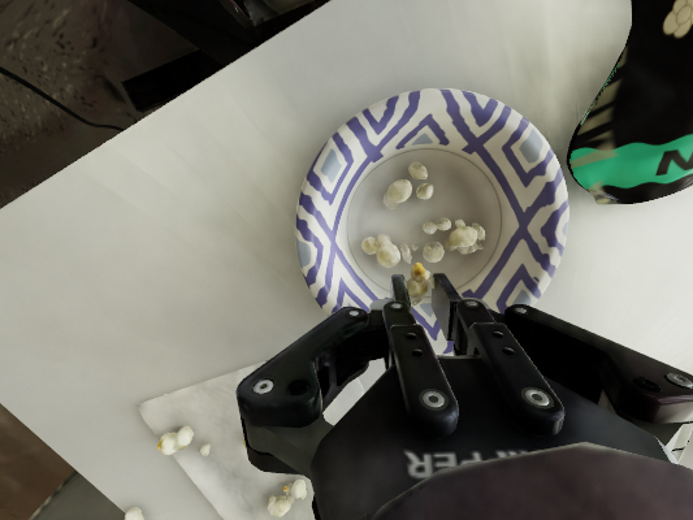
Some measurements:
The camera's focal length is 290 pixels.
Q: Between pixel (533,161) and the white popcorn at (181,440), which is nearer the lens?
A: pixel (533,161)
Q: In the actual world, the white popcorn at (181,440) is how far from pixel (533,161) in m? Just the number.
A: 0.315
Q: Pixel (537,200) or pixel (290,167): which one is nearer the camera?
A: pixel (537,200)
Q: From this vantage point, how far off is pixel (9,381) in m? Just the number.
A: 0.258
Q: Quick one: pixel (675,89) or pixel (567,268), which is farther out from the camera?
A: pixel (567,268)
Q: Length of the straight line joining pixel (567,268) and pixel (290,167) in m? Just the number.
A: 0.198
Q: What's the camera's distance to pixel (570,384) in m? Just the number.
A: 0.100
Q: Compute the norm of the vector from pixel (675,89) to pixel (537,200). Answer in m. Just the number.
A: 0.071
